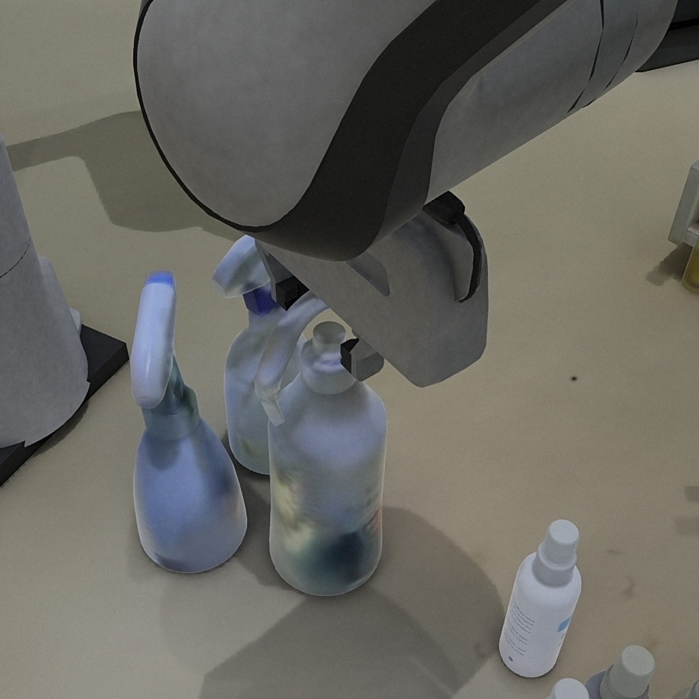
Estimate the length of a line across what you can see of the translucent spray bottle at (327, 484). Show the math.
Actual span ≈ 6.9 cm
Edges: (270, 481), (382, 487)
Apparent span = √((382 − 270)² + (487 − 481)²) = 112 px
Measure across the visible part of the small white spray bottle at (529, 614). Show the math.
Actual span ≈ 3.6 cm
Edges: (507, 607), (567, 627)
Apparent span = √((567 − 507)² + (627 − 607)²) = 63 px
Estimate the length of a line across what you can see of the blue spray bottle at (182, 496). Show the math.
Actual span ≈ 7.0 cm
Edges: (134, 507), (239, 485)
Apparent span = √((239 − 134)² + (507 − 485)²) = 107 px
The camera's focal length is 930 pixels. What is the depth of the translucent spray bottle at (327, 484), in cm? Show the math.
Depth = focal length × actual span ÷ apparent span = 930 × 6.9 ÷ 112 = 57.3 cm
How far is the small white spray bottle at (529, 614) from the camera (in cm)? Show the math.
Depth = focal length × actual span ÷ apparent span = 930 × 3.6 ÷ 63 = 53.1 cm
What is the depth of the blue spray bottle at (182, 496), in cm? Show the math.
Depth = focal length × actual span ÷ apparent span = 930 × 7.0 ÷ 107 = 60.8 cm
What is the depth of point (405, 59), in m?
0.20
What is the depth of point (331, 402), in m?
0.52
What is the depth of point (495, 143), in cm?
26.1
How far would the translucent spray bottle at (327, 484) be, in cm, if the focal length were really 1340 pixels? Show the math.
Depth = focal length × actual span ÷ apparent span = 1340 × 6.9 ÷ 112 = 82.6 cm
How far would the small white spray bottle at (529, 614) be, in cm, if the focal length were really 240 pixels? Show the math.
Depth = focal length × actual span ÷ apparent span = 240 × 3.6 ÷ 63 = 13.7 cm
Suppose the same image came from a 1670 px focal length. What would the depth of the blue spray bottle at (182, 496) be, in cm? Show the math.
Depth = focal length × actual span ÷ apparent span = 1670 × 7.0 ÷ 107 = 109.3 cm
